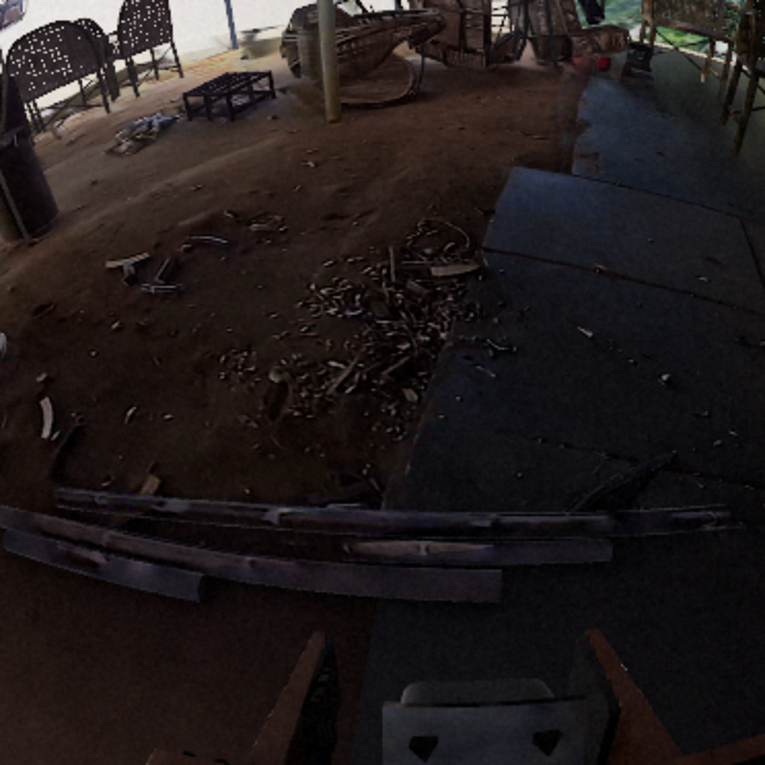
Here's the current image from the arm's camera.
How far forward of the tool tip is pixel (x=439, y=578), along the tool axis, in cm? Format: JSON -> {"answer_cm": 40}
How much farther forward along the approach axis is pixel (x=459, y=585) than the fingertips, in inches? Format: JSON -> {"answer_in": 16}
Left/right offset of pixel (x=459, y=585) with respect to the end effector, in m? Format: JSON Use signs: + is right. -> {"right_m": 0.02}
